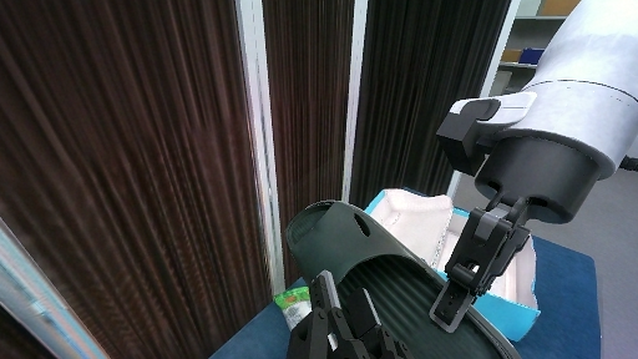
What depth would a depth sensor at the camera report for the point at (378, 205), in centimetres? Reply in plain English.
Depth: 83.8 cm.
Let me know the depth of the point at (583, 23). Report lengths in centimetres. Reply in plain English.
21.1 cm from the camera.
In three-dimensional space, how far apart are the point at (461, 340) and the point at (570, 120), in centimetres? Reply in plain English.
Roughly 19.1 cm.
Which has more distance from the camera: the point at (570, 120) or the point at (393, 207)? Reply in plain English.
The farther one is the point at (393, 207).
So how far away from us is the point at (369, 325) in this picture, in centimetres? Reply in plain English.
That's 21.0 cm.
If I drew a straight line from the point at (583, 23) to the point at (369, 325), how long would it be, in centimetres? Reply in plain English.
Around 30.7 cm.
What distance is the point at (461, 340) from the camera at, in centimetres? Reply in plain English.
Roughly 20.8 cm from the viewpoint.
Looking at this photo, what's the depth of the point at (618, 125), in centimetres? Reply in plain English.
Maybe 18.3 cm.
